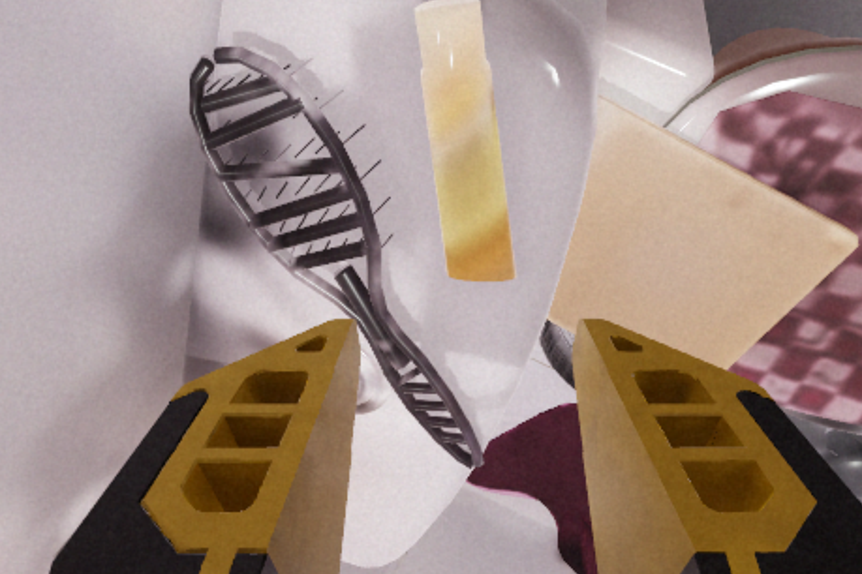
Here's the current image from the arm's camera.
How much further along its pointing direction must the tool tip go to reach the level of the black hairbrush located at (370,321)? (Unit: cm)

8.8

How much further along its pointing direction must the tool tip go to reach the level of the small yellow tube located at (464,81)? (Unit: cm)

9.7

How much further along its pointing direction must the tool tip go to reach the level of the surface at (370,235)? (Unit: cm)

9.6

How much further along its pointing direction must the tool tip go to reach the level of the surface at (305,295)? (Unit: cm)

11.6

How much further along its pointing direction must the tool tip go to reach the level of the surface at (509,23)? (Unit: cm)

11.8

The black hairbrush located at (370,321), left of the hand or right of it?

left

